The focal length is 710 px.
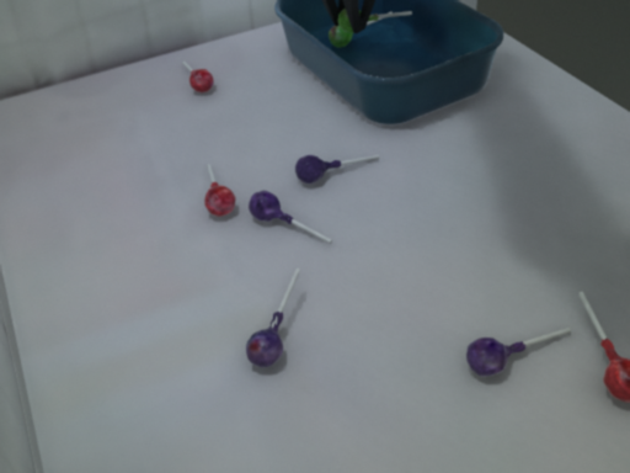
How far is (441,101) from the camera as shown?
0.72 meters

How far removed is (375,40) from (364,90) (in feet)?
0.60

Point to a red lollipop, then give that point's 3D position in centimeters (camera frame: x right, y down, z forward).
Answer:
(617, 375), at (19.2, 8.8, 45.3)

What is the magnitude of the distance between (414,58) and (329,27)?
0.404 ft

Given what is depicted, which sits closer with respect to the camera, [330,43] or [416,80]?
[416,80]

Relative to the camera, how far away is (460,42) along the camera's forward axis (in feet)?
2.57

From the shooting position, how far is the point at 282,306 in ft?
1.71

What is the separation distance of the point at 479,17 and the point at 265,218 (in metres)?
0.33

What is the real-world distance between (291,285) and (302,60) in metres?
0.36

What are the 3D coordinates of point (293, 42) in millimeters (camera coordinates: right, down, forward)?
(-24, -217, 799)

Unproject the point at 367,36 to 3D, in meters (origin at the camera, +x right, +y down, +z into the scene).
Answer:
(0.063, -0.240, 0.857)

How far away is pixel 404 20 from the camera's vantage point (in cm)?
86.4

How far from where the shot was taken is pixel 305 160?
2.114ft

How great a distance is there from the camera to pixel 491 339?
0.48 m

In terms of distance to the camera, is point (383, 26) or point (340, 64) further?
point (383, 26)

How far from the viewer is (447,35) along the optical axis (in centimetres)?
80.1

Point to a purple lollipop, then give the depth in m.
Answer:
(310, 173), 0.643 m

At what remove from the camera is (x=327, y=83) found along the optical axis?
2.516 feet

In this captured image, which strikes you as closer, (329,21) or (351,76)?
(351,76)
